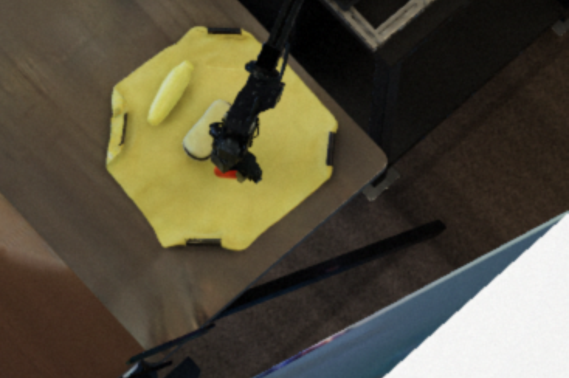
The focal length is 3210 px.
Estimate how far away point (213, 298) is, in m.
4.433
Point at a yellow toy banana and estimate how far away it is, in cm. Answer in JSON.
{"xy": [182, 79], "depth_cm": 449.6}
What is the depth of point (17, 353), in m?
4.307
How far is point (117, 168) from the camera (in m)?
4.493
